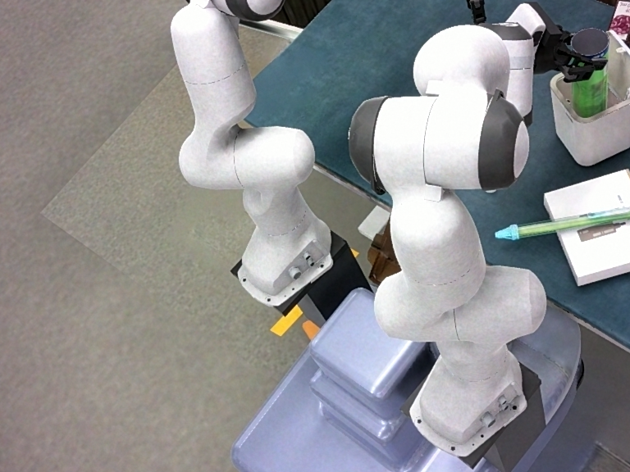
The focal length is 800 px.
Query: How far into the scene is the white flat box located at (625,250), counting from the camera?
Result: 4.9 ft
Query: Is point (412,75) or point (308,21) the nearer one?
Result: point (412,75)
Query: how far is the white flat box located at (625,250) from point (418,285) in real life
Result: 2.1 ft
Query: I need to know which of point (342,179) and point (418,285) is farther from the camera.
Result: point (342,179)
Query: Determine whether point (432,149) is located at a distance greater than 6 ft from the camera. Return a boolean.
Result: false
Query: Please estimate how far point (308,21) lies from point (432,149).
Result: 7.0 ft
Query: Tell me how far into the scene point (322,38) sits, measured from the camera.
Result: 6.8 ft
